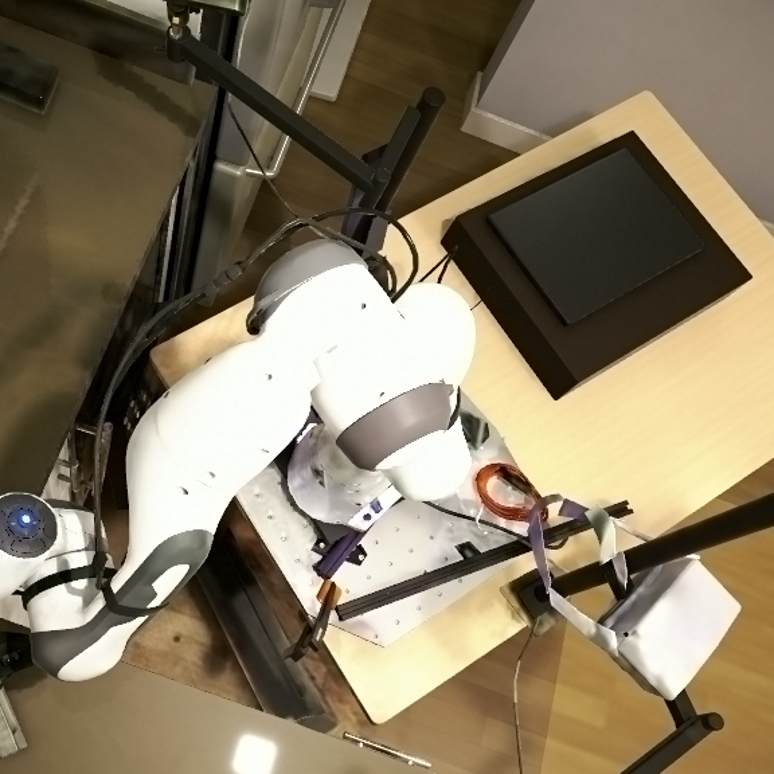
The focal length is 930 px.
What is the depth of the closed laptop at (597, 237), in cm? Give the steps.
Real size ≈ 23.9 cm
Edge pixels: (563, 177), (628, 291)
Size in pixels = √((628 − 563)² + (291 − 177)²) = 131 px
Depth = focal length × real size ÷ size in pixels = 930 × 23.9 ÷ 131 = 169.7 cm
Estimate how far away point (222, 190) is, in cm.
189.1
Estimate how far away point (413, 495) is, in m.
1.094
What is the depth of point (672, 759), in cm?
112.2
